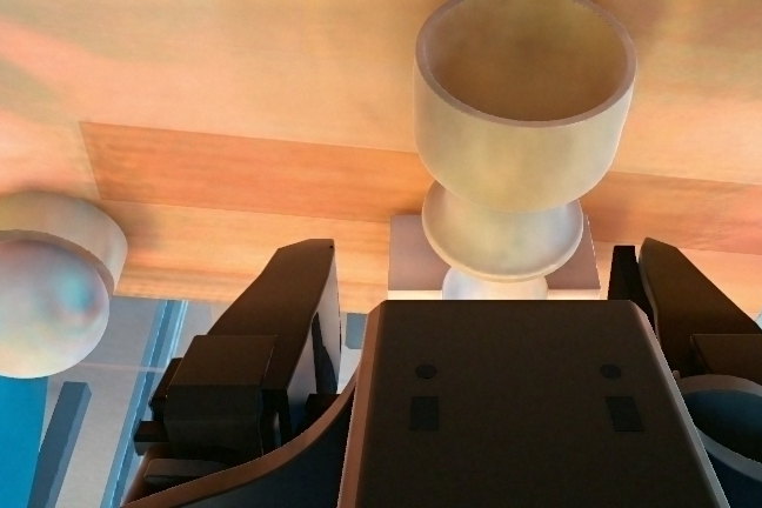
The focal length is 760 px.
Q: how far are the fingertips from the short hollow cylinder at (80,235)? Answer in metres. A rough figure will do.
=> 0.13 m.
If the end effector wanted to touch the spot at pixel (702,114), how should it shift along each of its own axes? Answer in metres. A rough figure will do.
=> 0.06 m right, 0.01 m up, 0.07 m forward.
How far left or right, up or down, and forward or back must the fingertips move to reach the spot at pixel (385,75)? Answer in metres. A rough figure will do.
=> 0.02 m left, 0.02 m up, 0.06 m forward.
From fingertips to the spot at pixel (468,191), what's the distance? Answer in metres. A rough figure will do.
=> 0.02 m.
